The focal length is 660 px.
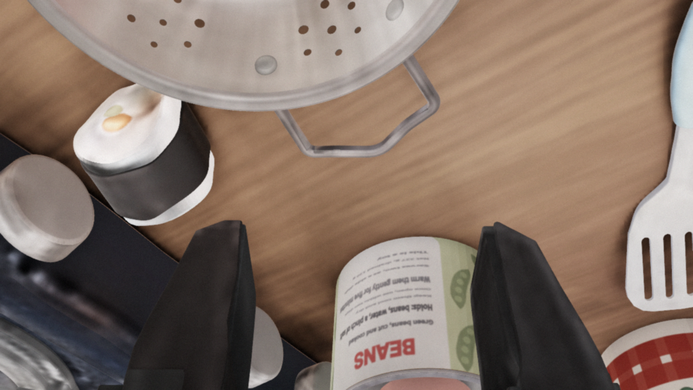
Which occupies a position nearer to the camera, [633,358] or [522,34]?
[522,34]

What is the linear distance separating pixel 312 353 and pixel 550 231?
0.119 m

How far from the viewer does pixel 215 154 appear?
0.694 feet

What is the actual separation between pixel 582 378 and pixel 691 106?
108 millimetres

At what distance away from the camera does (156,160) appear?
6.87 inches

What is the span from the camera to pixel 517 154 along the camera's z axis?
0.207m

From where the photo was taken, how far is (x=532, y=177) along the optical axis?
21.4 centimetres

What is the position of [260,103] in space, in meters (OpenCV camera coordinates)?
(-0.020, -0.021, 0.150)

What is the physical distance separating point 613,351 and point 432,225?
0.106 metres

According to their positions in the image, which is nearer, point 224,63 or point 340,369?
point 224,63

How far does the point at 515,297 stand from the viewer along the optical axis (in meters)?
0.119

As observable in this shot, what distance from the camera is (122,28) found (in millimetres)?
145

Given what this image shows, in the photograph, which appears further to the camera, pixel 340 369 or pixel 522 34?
pixel 340 369

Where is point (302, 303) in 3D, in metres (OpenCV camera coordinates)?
(-0.018, 0.043, 0.264)

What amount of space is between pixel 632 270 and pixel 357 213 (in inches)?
3.77

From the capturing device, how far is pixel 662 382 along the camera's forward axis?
248mm

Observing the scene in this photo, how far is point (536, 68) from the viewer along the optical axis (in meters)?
0.185

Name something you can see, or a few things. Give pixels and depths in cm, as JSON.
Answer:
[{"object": "silver bowl", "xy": [260, 72], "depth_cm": 15.2}]
